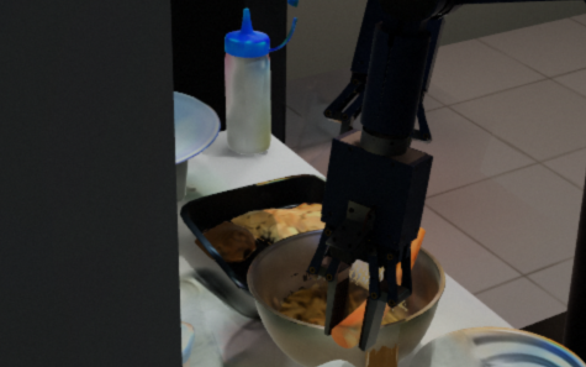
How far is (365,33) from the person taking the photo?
133.6 centimetres

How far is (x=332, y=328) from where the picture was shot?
119.6cm

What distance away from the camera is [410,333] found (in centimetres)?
133.5

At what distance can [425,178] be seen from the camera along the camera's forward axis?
112.0 cm

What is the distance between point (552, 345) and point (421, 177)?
387 mm

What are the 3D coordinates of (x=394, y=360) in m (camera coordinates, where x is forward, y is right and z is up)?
(1.339, 0.106, -0.185)

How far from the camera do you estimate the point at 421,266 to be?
56.89 inches

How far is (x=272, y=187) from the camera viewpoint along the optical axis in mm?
1691

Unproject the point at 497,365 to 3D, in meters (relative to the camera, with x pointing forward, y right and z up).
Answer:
(1.402, 0.226, -0.200)

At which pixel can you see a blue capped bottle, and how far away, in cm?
[257,118], 181.3 cm

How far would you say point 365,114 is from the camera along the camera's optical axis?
1098 millimetres

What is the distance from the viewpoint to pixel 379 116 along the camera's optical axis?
1088 mm
